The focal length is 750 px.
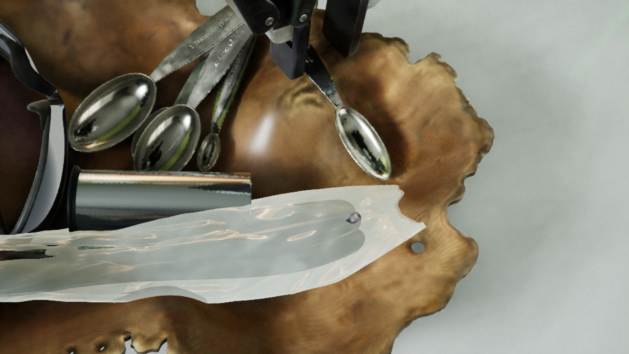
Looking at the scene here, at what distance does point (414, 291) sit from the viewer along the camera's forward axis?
11.99 inches

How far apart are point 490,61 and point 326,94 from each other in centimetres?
14.4

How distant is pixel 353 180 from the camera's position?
36.8cm

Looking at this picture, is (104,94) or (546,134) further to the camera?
(546,134)

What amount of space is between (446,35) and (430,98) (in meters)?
0.11

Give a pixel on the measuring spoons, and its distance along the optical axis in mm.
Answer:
(155, 134), 374 mm

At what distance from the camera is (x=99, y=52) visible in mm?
394

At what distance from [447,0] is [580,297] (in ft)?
0.72

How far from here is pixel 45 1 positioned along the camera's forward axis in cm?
39.3

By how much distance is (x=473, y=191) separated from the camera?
15.93 inches

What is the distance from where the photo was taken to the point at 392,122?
0.39 metres

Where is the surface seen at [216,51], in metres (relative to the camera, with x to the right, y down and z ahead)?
(-0.050, -0.064, 0.385)

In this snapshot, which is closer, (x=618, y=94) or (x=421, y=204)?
(x=421, y=204)

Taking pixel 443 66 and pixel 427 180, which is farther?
pixel 443 66

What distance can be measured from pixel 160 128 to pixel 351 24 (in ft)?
0.35

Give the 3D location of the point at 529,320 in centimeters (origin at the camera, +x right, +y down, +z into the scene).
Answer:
(10.4, 6.9, 36.2)

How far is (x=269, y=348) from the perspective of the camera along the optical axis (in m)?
0.30

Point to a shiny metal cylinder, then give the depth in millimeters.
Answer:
(100, 192), 327 millimeters

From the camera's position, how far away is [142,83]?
38.2 centimetres
